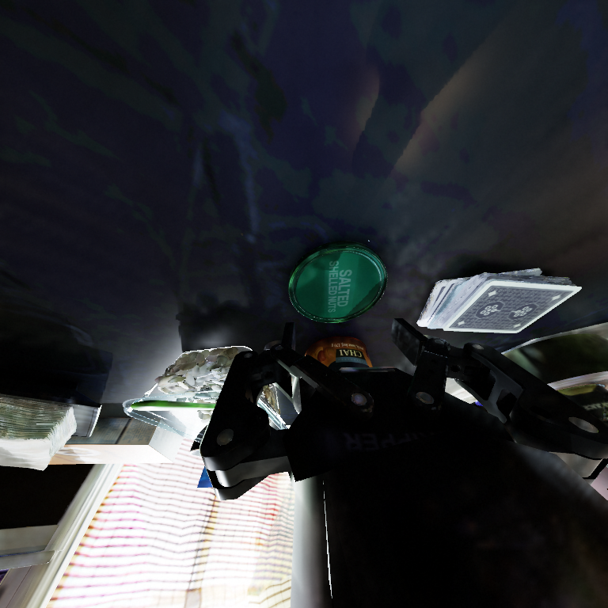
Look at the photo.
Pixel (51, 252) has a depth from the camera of 136 millimetres.
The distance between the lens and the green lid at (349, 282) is 157 millimetres.
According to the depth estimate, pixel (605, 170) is 112 millimetres from the camera.
